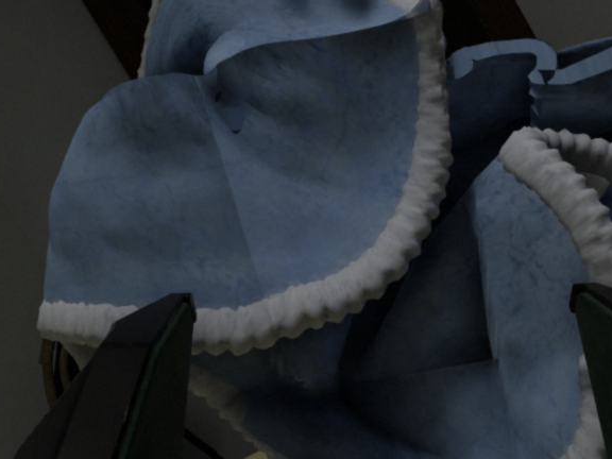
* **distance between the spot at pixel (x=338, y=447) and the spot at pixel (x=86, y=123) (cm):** 10
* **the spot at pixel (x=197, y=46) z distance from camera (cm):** 19
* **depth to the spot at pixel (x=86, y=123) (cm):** 17
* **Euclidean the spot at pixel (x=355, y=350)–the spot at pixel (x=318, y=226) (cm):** 5
